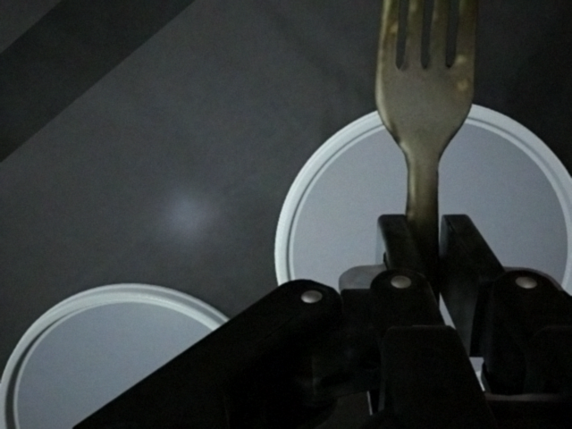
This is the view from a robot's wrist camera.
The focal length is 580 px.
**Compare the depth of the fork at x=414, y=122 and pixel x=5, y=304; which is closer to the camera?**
the fork at x=414, y=122

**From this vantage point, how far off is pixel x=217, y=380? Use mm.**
90 millimeters

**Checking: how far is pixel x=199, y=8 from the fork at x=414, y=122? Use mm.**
102 millimeters

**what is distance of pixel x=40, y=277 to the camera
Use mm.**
241 millimeters

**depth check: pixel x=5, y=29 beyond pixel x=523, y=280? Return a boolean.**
true

